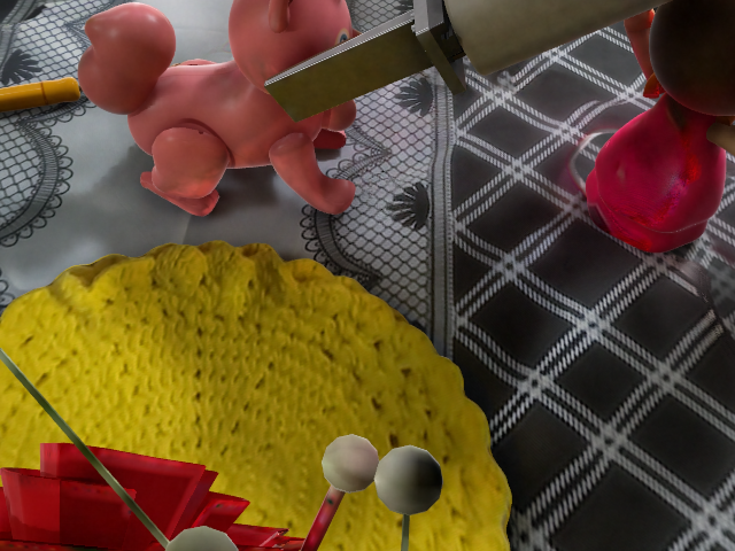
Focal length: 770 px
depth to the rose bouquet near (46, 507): 14.7 centimeters.
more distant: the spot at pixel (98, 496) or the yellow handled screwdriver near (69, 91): The yellow handled screwdriver near (69, 91).
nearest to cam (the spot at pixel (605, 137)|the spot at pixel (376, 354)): The spot at pixel (376, 354).
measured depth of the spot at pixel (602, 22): 30.6 centimeters.
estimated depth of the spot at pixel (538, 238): 46.2 centimeters.
